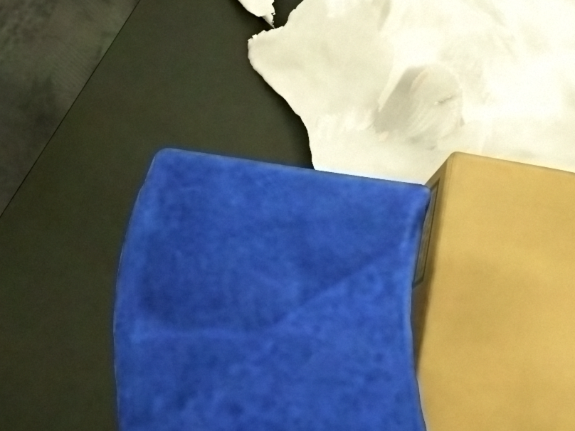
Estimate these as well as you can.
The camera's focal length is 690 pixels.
Input: Estimate, in the real 3D scene, the distance from the blue wavy slab at column 270, row 395 to the surface at column 35, row 221. Give it in m.
Output: 0.39 m.
Input: Which of the surface at column 512, row 30 and the blue wavy slab at column 270, row 395 is at the greater distance from the camera?
Output: The surface at column 512, row 30.
Input: Let me know the depth of the surface at column 35, row 221. Give it in m.
Output: 0.49 m.
Input: How far does the surface at column 52, row 422 lie from the point of view of this shot in m?
Output: 0.46 m.
Input: what is distance of the surface at column 571, row 238 to the camera
Give it in m.
Output: 0.23 m.
Input: Tell me how far into the scene the surface at column 38, row 166 sits, measured from the camera. Give it in m.
Output: 0.50 m.
Input: In this picture, how far from the camera is the surface at column 504, row 113 in m?
Output: 0.46 m.
Input: Could you work out the distance between the surface at column 512, row 30 and the surface at column 504, row 113 in m?
Output: 0.06 m.
